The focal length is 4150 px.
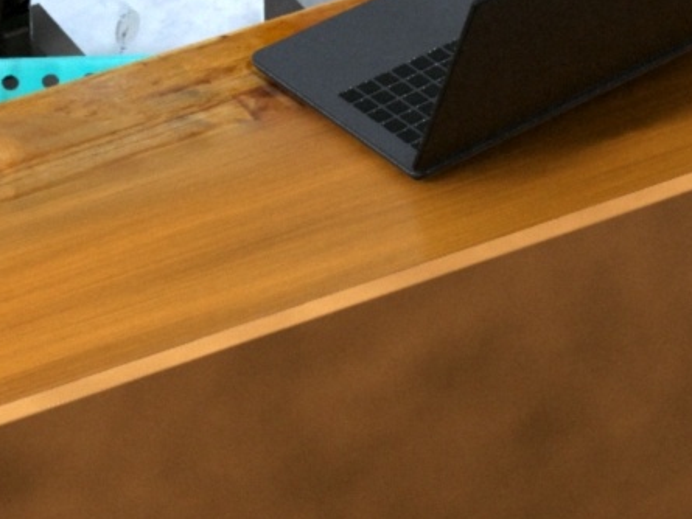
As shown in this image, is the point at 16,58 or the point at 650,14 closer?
the point at 650,14

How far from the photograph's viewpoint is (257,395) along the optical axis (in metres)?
3.203

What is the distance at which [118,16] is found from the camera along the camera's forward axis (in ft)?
14.346

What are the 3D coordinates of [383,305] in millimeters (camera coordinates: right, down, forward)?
(29, 36, 3218)

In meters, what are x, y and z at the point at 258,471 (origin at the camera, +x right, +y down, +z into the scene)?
(-0.068, 0.166, 3.249)

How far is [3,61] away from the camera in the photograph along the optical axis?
3.652 m

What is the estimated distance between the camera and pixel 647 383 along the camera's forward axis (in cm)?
341.8

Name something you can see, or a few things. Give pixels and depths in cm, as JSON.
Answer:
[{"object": "dark open laptop computer", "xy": [619, 20], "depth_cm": 334.6}]

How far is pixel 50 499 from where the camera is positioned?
3154 mm

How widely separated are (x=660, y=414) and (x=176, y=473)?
46.2 centimetres

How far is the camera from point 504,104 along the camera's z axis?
3328 millimetres

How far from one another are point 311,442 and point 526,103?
33.3 cm

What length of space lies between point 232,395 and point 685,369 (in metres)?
0.441

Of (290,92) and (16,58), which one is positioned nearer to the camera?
(290,92)

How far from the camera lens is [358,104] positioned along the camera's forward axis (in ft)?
11.120

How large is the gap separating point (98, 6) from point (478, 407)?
3.874 ft

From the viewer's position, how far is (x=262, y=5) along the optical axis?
4.419 meters
